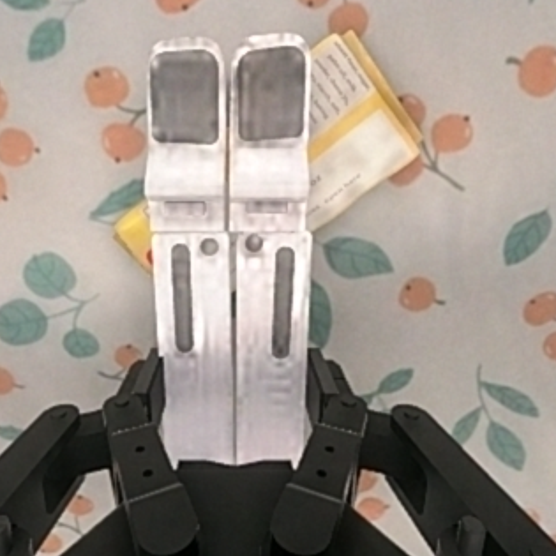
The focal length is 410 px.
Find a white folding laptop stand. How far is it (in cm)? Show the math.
Location: (262, 313)
Endpoints: (151, 252), (310, 251)
Apparent size = √((310 − 151)² + (252 − 251)²) = 159 px
Actual size ≈ 6.0 cm
Depth = focal length × actual size ÷ apparent size = 410 × 6.0 ÷ 159 = 15.5 cm
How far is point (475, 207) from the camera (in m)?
0.236
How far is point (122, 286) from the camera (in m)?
0.249
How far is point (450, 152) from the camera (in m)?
0.228
